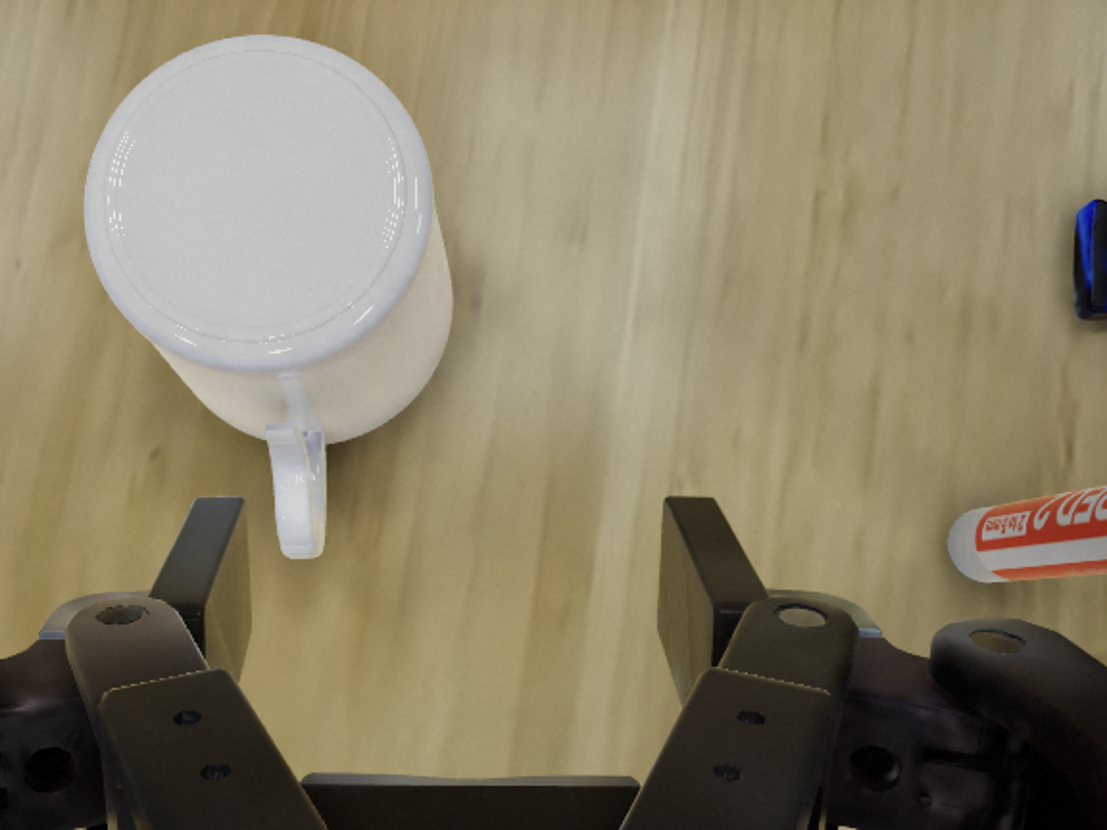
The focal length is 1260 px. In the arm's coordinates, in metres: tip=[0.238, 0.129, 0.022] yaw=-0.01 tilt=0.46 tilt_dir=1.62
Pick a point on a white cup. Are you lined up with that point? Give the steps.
White cup: pixel (337, 327)
Spot straight below the gripper: (456, 575)
Gap right in the image: about -0.021 m
Gap up in the image: about 0.042 m
Image right, in the arm's axes = (cos(yaw), sin(yaw)) = (cos(-0.01), sin(-0.01)) = (1.000, -0.010)
Image up, in the arm's axes = (-sin(yaw), cos(yaw)) = (0.010, 1.000)
Move = gap right * image right + gap up * image up = -0.021 * (1.000, -0.010) + 0.042 * (0.010, 1.000) = (-0.021, 0.042) m
Goal = tip + move = (0.238, 0.129) + (-0.021, 0.042) = (0.217, 0.171) m
Distance to move = sqrt((-0.021)^2 + 0.042^2) = 0.047 m
Lined up (within 0.02 m)? 0.047 >= 0.02, so no
